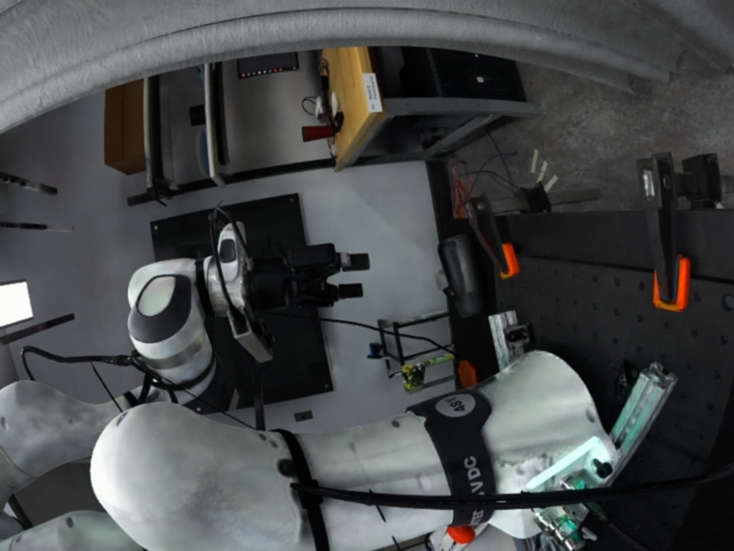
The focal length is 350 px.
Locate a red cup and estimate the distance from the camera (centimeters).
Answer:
(307, 136), 168.3 centimeters

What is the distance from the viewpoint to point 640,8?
0.305 metres

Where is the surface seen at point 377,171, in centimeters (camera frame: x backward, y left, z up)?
(-206.9, -6.2, 64.1)

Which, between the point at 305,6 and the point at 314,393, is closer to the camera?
the point at 305,6

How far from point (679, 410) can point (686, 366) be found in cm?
3.7

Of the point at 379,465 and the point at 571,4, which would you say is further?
the point at 571,4

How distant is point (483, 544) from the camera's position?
0.362m

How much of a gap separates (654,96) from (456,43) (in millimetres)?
728

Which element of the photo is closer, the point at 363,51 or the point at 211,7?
the point at 211,7

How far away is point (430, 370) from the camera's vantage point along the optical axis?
2.252 metres

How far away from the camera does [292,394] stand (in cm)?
201.0

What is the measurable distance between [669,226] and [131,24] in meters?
0.650

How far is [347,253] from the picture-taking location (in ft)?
1.436

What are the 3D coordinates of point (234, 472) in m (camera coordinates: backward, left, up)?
(-0.177, 0.081, -0.120)

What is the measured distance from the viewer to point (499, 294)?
41.0cm

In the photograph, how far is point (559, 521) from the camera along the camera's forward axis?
0.732 feet

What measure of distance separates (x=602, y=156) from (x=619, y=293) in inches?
43.02

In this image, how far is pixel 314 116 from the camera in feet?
6.406

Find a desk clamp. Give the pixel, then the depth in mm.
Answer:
(481,215), 377 mm

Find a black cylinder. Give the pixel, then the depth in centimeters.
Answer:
(463, 291), 45.9 centimeters
